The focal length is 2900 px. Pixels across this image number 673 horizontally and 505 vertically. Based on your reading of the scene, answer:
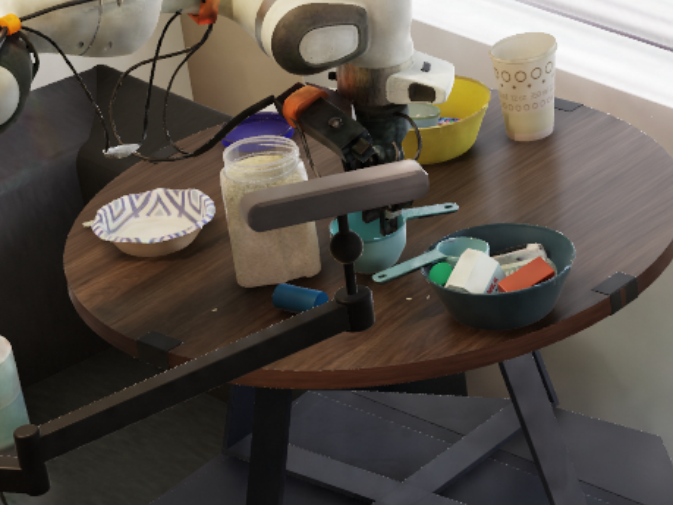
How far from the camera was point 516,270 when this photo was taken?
324.3 cm

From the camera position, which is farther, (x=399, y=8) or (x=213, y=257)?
(x=213, y=257)

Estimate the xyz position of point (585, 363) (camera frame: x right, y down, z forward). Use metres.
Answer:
(0.398, 0.177, 4.633)

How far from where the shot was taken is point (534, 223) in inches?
137.77

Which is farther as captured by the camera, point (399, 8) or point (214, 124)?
point (214, 124)

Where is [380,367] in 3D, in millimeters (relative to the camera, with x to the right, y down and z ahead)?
(49, 128, 3229)

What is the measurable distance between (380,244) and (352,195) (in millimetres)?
737

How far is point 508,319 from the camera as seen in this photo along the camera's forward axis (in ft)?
10.636

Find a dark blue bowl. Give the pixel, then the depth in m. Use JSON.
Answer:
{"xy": [537, 303], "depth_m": 3.237}

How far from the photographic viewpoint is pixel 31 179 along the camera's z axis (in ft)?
15.215

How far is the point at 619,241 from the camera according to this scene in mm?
3431

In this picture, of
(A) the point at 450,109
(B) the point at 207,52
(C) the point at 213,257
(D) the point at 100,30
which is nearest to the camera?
(D) the point at 100,30

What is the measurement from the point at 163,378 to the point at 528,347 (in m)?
0.741

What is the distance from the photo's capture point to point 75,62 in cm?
509.0

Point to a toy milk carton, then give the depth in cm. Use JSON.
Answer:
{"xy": [471, 279], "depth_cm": 322.5}

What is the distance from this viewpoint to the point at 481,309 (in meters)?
3.231

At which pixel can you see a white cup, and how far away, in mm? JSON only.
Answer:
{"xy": [531, 56], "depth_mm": 3733}

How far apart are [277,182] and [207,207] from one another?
0.651ft

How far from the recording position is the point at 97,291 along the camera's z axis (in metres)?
3.478

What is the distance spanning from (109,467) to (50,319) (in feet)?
1.166
